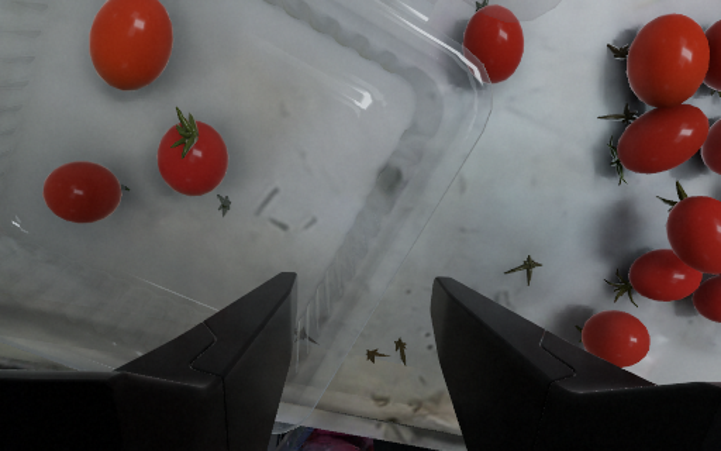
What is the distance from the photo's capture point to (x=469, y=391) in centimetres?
8.3

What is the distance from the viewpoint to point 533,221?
203 mm

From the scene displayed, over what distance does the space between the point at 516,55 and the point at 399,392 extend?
0.546 ft

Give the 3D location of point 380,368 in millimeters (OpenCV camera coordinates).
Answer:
(11, 76, 225)

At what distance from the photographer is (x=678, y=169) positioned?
19.6 centimetres

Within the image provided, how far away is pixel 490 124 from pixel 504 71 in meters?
0.029

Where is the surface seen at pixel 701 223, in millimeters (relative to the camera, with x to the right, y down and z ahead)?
(129, -1, 161)

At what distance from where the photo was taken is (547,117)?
0.610 ft

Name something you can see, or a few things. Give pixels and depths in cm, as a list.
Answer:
- cherry tomato (654,279): 19.3 cm

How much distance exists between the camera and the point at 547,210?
20.1cm

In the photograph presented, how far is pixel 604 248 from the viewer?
0.209 m

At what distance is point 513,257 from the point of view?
0.209m

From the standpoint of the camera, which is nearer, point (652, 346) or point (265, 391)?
point (265, 391)

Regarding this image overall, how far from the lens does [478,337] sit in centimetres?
7.9

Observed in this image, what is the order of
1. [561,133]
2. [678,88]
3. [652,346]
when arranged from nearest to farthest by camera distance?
[678,88] < [561,133] < [652,346]

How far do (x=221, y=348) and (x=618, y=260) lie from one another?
0.690 ft

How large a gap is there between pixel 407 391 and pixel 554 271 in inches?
3.80

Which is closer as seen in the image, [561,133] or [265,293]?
[265,293]
